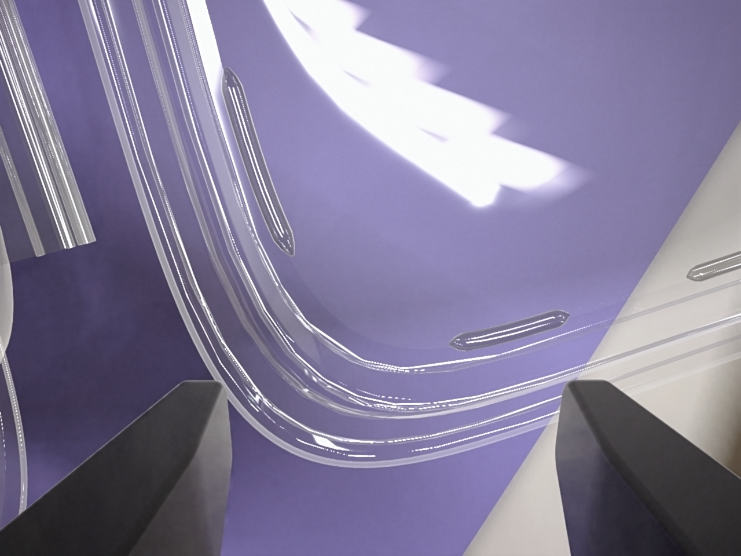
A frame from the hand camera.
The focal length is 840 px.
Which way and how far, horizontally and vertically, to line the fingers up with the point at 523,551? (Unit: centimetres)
3 cm to the right and 9 cm down, roughly.

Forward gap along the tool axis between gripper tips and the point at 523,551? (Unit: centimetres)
About 7 cm, forward only.

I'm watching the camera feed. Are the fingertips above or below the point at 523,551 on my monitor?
The fingertips appear above the point at 523,551 in the image.

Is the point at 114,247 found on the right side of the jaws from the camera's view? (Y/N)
N.

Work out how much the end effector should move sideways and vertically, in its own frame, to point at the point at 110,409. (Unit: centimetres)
The in-plane displacement from the gripper axis to the point at 110,409 amounts to 6 cm to the left and 5 cm down.

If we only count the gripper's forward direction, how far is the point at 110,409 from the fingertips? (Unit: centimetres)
7 cm more.

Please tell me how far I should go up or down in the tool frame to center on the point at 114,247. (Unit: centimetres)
In the tool frame, the vertical correction needed to align with the point at 114,247 is 2 cm down.

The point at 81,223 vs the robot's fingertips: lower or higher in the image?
The point at 81,223 is higher in the image.

